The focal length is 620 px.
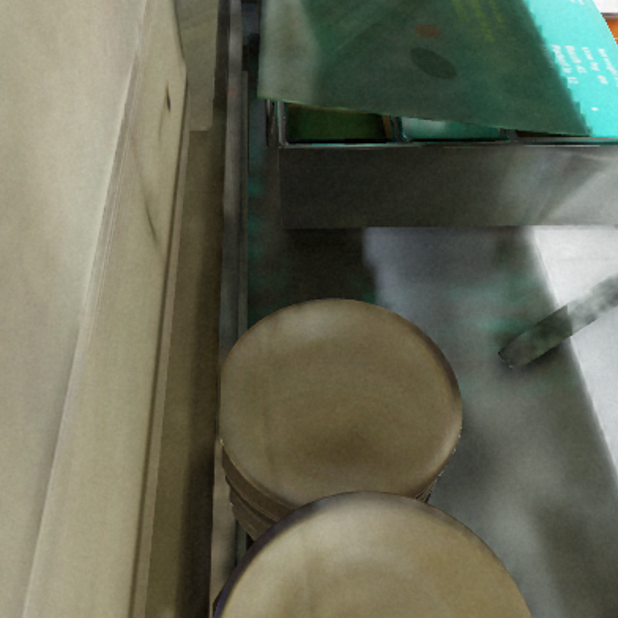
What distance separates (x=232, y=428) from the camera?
13.26 inches

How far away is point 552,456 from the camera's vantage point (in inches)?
17.73

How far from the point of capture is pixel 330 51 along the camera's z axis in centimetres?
54.1

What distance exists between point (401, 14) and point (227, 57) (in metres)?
0.181

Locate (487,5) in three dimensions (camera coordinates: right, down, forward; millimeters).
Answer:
(177, -299, 615)

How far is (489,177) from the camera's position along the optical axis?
1.777 feet

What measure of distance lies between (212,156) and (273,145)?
0.757 feet

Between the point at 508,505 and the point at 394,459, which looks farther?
the point at 508,505

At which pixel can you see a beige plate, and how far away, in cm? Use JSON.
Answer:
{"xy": [350, 366], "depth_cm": 37.2}

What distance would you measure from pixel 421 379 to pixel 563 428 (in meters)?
0.173

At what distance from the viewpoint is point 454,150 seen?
517 millimetres

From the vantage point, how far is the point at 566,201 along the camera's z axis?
568mm

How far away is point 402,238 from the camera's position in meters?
0.587

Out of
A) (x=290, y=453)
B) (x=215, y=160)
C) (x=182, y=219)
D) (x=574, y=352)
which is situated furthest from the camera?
(x=574, y=352)

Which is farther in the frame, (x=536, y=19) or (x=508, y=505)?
(x=536, y=19)

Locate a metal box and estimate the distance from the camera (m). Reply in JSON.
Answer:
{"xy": [495, 183], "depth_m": 0.548}

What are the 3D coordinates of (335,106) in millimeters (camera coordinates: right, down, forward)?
(21, -158, 489)

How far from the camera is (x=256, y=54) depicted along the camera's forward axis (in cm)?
77.5

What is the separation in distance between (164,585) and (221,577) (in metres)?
0.053
